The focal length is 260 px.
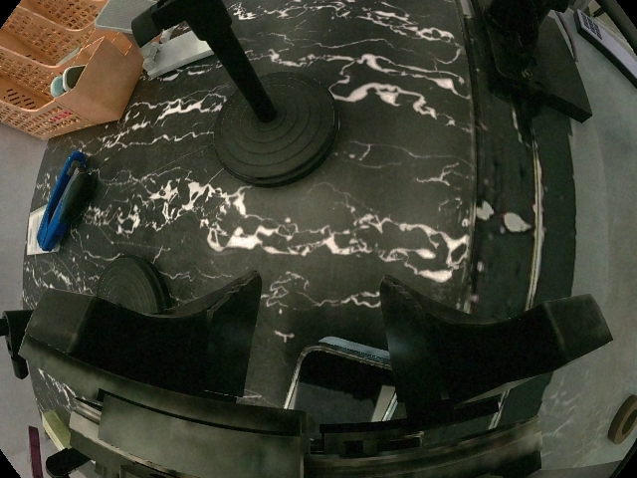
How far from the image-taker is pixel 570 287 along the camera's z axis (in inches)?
6.45

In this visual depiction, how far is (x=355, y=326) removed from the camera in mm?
191

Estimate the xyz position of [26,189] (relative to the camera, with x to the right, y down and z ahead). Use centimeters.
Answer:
(-59.9, -10.1, 28.9)

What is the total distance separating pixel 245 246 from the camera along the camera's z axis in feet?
0.689

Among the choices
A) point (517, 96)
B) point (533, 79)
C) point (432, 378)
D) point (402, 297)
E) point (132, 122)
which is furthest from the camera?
point (132, 122)

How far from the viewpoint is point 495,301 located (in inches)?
7.07

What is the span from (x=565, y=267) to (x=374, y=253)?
7.51 inches

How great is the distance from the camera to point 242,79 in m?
0.138

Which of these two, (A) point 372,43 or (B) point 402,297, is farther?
(A) point 372,43

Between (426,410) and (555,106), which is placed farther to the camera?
(555,106)

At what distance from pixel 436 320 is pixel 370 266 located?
0.115 meters

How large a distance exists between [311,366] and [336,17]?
0.347 metres

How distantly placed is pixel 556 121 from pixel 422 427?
0.312 meters

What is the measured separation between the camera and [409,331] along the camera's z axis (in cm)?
9.7

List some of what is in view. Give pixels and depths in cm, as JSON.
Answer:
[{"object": "blue stapler", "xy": [74, 201], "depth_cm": 22.6}, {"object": "black phone stand", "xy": [271, 152], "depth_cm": 19.3}]

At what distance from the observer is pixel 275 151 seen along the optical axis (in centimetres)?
19.3

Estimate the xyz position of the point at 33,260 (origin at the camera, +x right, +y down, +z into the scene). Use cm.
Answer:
(-51.9, 3.9, 27.3)

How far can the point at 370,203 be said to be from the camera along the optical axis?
0.199 metres
